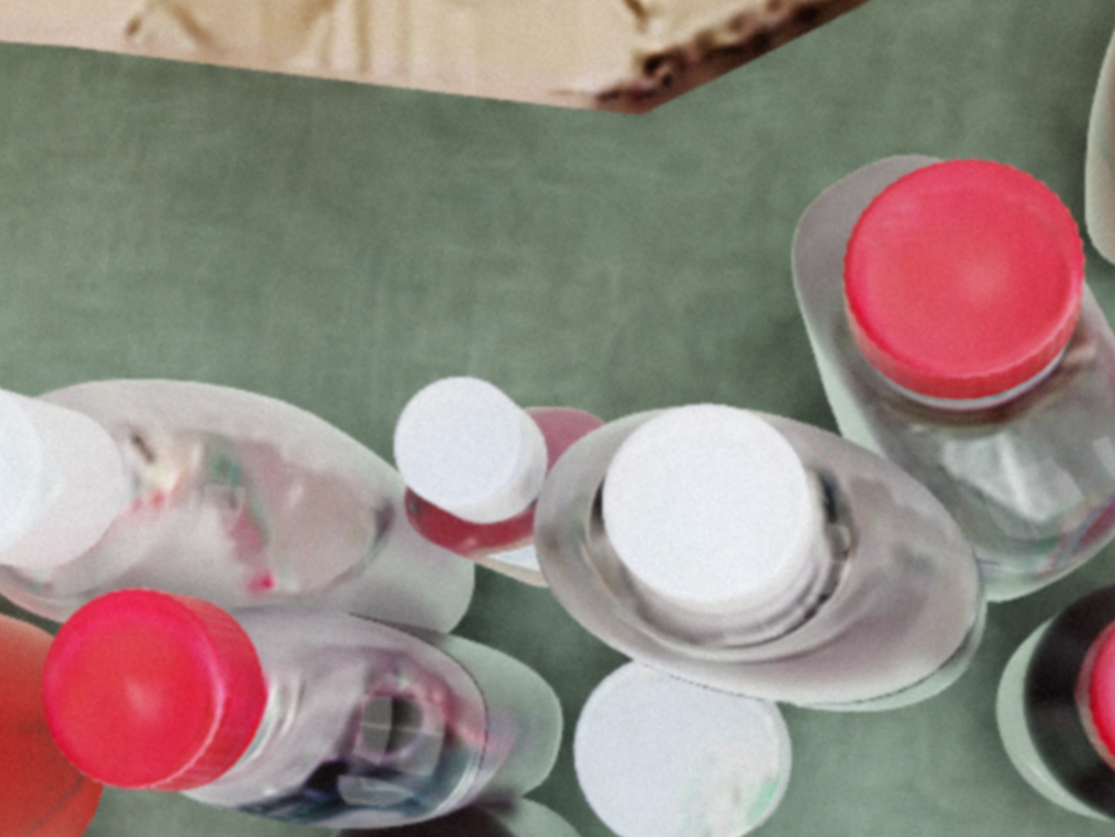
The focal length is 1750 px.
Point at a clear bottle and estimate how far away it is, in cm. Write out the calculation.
Position in the image: (301, 686)
Endpoints: (279, 821), (320, 607)
Span in pixels = √((320 − 279)² + (821 − 607)²) = 218 px
Actual span ≈ 3.8 cm
Depth = focal length × actual span / span in pixels = 1750 × 3.8 / 218 = 30.5 cm
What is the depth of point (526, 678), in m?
0.38
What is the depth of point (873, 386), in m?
0.27
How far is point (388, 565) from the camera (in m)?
0.34
